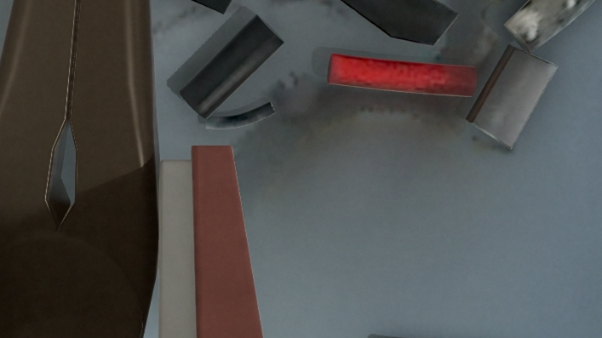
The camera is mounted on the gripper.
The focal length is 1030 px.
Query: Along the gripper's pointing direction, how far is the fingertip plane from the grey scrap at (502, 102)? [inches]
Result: That'd be 1.7 in.
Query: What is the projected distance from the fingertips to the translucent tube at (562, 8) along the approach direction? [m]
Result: That'd be 0.046 m.
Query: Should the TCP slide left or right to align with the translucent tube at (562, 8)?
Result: Looks like right.
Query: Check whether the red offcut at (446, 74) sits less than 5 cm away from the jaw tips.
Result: Nope
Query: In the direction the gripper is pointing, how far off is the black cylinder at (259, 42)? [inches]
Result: The black cylinder at (259, 42) is 1.8 in ahead.
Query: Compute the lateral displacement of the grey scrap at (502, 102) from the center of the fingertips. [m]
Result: It's 0.059 m right.
